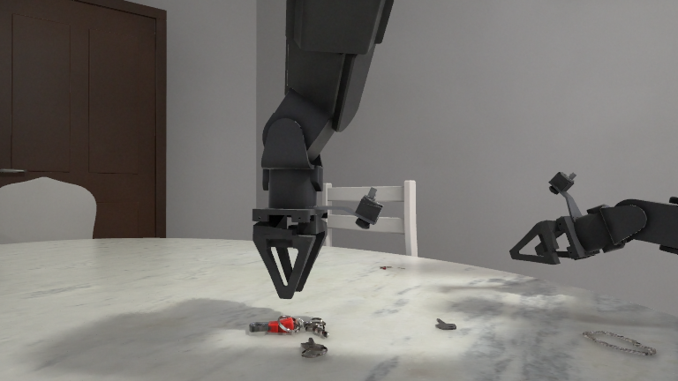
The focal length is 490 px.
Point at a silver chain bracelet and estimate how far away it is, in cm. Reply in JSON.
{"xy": [654, 352], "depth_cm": 48.6}
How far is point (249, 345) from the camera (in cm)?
52.1
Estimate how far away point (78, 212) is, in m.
2.015
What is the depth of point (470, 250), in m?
2.308
